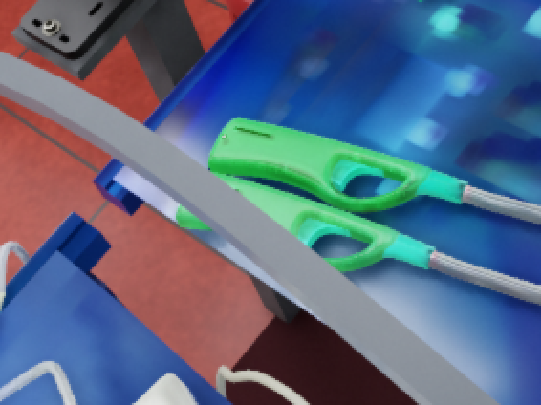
* **closer to viewer the spot at (425, 256) vs the spot at (31, 21):** The spot at (425, 256)
* **closer to viewer the spot at (180, 71) vs the green lighter located at (310, 220):** The green lighter located at (310, 220)
* **the spot at (0, 302) distance from lens:** 58.7 centimetres
* **depth to the spot at (316, 224):** 55.8 centimetres
* **the spot at (291, 140) z-depth:** 58.6 centimetres
* **3D dist the spot at (31, 21) to the spot at (238, 144):** 23.1 centimetres
